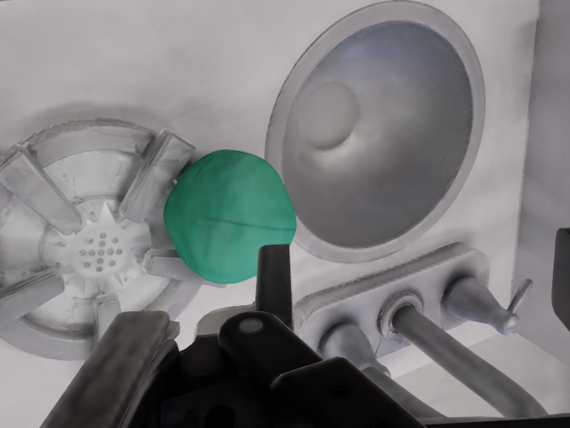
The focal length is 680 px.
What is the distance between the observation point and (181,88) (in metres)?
0.347

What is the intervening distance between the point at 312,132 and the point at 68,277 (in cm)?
20.4

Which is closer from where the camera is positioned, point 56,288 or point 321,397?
point 321,397

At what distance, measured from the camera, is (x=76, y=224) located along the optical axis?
31.9 cm

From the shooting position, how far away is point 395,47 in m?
0.450

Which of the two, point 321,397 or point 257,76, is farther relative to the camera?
point 257,76

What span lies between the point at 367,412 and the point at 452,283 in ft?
1.304

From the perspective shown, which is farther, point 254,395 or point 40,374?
point 40,374

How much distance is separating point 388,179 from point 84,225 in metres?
0.234

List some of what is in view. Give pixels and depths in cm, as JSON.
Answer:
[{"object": "toy sink", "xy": [339, 120], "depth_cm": 48.1}, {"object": "tap handle", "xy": [476, 302], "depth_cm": 45.9}, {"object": "toy tap spout", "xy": [472, 369], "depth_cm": 39.8}]

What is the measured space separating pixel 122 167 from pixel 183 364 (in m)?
0.238

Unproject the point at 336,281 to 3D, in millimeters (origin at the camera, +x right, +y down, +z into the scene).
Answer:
(34, 44, 448)

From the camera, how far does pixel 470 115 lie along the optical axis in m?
0.455

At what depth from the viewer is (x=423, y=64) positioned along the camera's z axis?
45.7 cm

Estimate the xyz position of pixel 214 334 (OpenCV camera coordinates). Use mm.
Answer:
(-13, 23, 129)

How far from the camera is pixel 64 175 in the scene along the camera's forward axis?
32.9 centimetres

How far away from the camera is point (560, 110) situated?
0.456 metres

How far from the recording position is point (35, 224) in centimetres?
32.9
